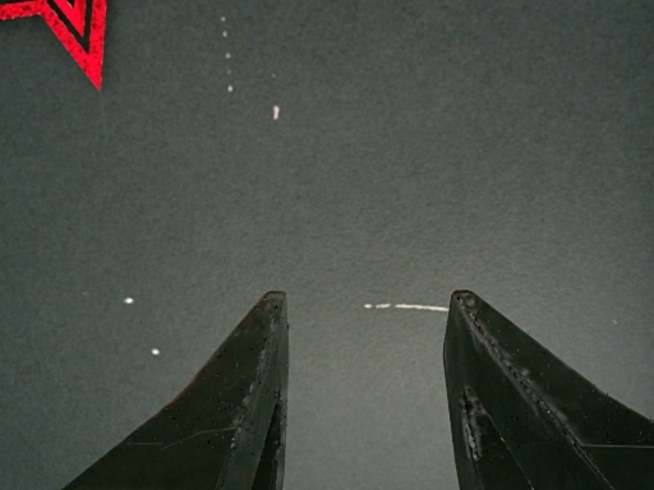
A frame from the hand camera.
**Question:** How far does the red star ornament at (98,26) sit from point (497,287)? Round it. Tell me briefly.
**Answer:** Estimated: 8 inches.

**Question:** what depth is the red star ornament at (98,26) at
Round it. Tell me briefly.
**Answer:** The red star ornament at (98,26) sits about 9 inches away.

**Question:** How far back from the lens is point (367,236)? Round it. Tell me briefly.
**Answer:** Looks like 10 inches.

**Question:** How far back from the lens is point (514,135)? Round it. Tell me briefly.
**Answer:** Roughly 10 inches.

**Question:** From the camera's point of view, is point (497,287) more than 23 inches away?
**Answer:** no

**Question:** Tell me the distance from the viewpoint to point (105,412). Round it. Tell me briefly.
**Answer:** Roughly 11 inches from the viewpoint.

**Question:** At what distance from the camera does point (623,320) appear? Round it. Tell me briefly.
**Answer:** Roughly 10 inches.

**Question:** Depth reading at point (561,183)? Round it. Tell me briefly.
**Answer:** I'd estimate 10 inches.

